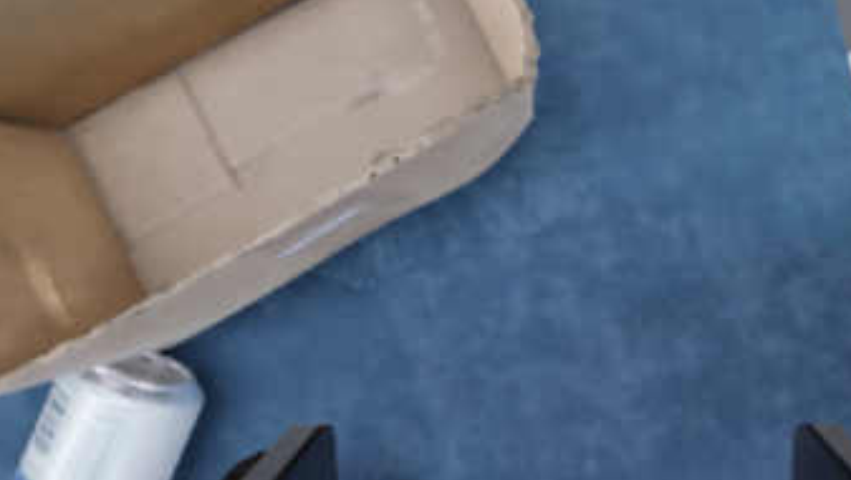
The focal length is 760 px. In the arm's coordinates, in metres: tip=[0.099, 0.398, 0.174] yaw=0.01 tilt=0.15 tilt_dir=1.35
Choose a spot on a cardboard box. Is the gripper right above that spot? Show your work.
Cardboard box: at (135, 44)
Spot straight below the gripper: (542, 326)
Offset right in the picture ≈ -0.187 m
Offset up in the picture ≈ 0.137 m
Picture right, in the arm's axes = (cos(yaw), sin(yaw)) = (cos(0.01), sin(0.01)) = (1.000, 0.010)
Picture up, in the arm's axes = (-sin(yaw), cos(yaw)) = (-0.010, 1.000)
Move = offset right × picture right + offset up × picture up = -0.187 × (1.000, 0.010) + 0.137 × (-0.010, 1.000) = (-0.188, 0.135) m
Target = tip + move = (0.099, 0.398) + (-0.188, 0.135) = (-0.089, 0.533) m
Length of the move = √((-0.188)² + 0.135²) = 0.231 m
Lined up (within 0.02 m)? 0.231 ≥ 0.02, so no
